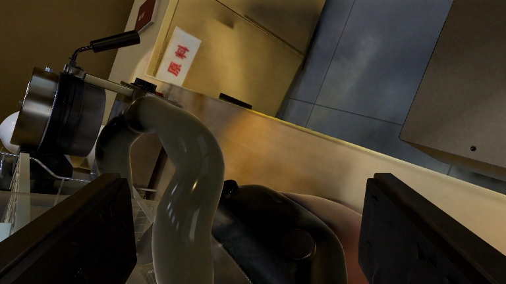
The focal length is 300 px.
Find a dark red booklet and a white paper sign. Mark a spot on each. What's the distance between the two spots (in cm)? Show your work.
Dark red booklet: at (143, 18), depth: about 117.0 cm
White paper sign: at (182, 56), depth: about 108.4 cm
Gap across the image: about 24.9 cm
Depth gap = 117.0 - 108.4 = 8.6 cm
Total distance = sqrt(gap across the image^2 + depth gap^2) = sqrt(24.9^2 + 8.6^2) = 26.3 cm
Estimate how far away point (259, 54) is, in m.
1.275
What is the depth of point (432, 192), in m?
0.283
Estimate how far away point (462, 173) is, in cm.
86.2
